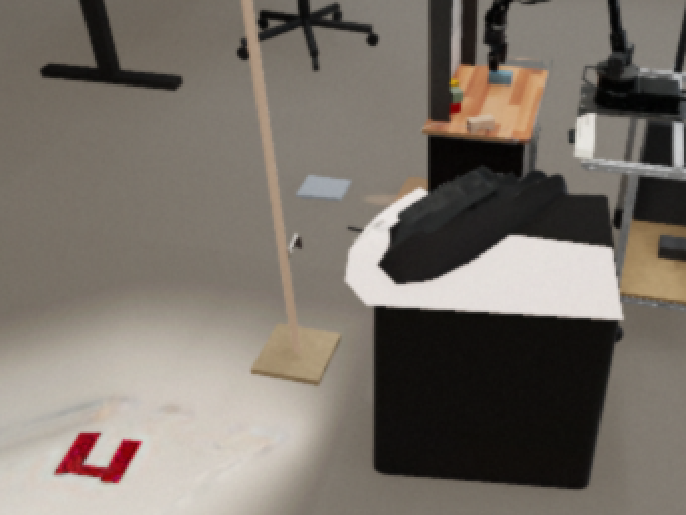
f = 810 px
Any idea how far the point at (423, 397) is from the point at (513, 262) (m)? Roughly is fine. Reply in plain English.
Best guess: 0.3 m.
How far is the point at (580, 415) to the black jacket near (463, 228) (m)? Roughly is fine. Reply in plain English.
Somewhere around 0.4 m.
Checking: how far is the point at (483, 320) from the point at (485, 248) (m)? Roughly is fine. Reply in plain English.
Somewhere around 0.2 m.
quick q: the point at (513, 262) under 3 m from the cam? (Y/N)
Y
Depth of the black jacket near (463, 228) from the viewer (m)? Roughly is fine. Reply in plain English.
Roughly 1.6 m from the viewpoint.
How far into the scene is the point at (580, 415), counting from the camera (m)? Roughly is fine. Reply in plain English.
Looks like 1.6 m.
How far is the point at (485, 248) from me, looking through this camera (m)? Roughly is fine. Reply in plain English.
Its depth is about 1.6 m.
